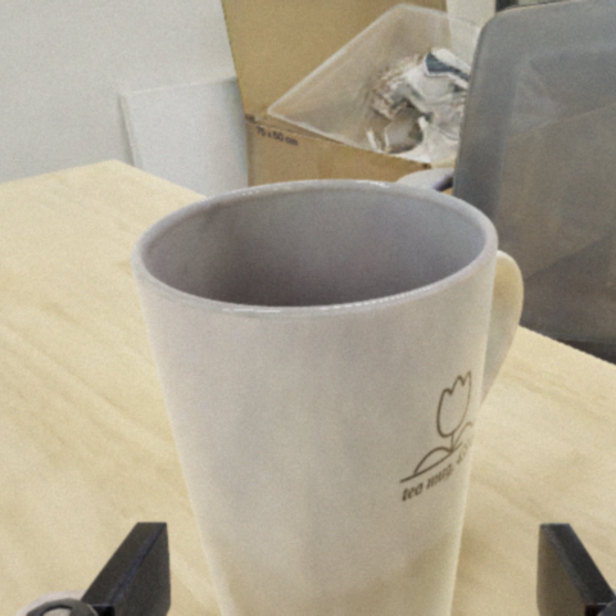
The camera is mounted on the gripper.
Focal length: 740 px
Along the gripper's pointing direction, the point at [543, 339] lies ahead of the fingertips by 20.2 cm.
Along the gripper's pointing direction, the point at [235, 214] lies ahead of the fingertips by 3.0 cm.
Along the gripper's pointing direction, the point at [14, 478] lies ahead of the fingertips by 10.8 cm.
